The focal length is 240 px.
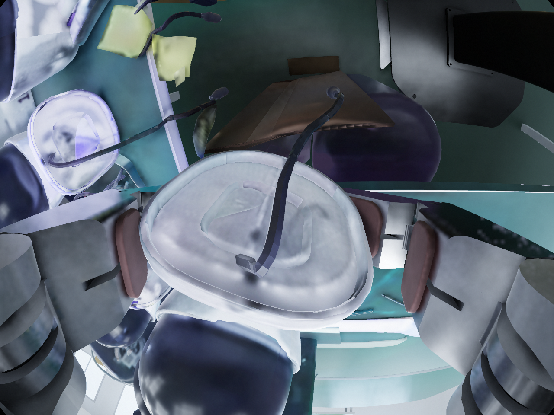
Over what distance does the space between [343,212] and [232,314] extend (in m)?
0.076

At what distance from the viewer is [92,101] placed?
16.6 centimetres

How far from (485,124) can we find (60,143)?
3.147 feet

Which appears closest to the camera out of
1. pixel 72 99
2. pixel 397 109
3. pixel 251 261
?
pixel 251 261

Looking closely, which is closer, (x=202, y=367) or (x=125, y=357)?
(x=202, y=367)

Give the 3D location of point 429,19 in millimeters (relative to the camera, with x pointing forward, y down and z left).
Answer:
(382, -495, -402)

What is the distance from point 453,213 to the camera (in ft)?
0.229

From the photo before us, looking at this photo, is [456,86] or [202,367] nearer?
[202,367]

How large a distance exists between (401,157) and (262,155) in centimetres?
40.5

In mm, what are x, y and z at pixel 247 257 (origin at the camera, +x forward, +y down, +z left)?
(78, 17, 10)

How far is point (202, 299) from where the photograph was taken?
67mm

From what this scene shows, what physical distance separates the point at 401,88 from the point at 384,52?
157 mm

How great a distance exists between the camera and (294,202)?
123 millimetres

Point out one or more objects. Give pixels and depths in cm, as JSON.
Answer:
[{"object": "yellow sticky tags", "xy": [122, 20], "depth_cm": 12.3}]

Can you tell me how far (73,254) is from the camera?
4.3cm

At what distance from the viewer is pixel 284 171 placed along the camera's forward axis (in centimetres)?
9.6

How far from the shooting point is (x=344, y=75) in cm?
61.6

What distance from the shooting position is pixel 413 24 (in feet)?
1.331
